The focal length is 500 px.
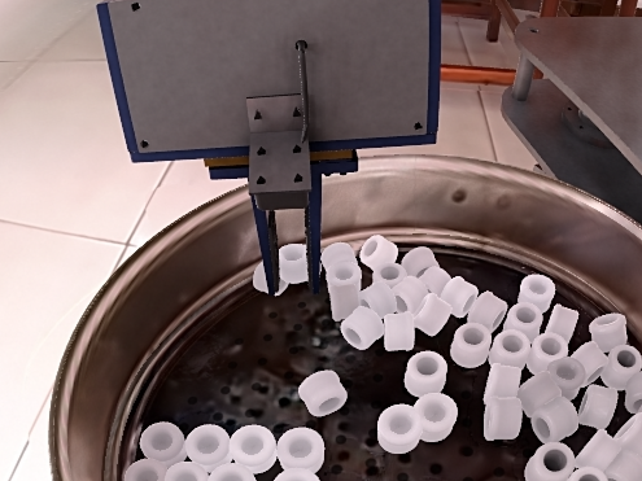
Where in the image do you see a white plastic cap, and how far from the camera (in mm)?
(441, 418), 251 mm

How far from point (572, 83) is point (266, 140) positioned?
1.028 ft

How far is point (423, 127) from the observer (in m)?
0.232

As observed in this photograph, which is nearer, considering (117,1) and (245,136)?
(117,1)

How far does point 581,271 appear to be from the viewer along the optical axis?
0.312 metres

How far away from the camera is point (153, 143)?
0.229 meters

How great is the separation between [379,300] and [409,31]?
0.167m

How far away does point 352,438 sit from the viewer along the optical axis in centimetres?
25.9

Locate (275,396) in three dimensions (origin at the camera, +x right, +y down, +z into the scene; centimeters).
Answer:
(-2.4, 9.2, 28.4)

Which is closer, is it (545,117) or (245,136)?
(245,136)

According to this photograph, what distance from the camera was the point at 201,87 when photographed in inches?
8.38

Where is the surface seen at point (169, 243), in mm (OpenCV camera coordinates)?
(-90, 3, 286)

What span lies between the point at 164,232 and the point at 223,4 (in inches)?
5.62

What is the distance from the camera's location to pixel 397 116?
0.227 metres

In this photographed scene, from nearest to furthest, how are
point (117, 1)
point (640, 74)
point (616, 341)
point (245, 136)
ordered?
point (117, 1) < point (245, 136) < point (616, 341) < point (640, 74)

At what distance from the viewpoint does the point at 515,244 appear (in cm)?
34.7

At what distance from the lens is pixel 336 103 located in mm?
221

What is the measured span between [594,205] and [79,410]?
12.11 inches
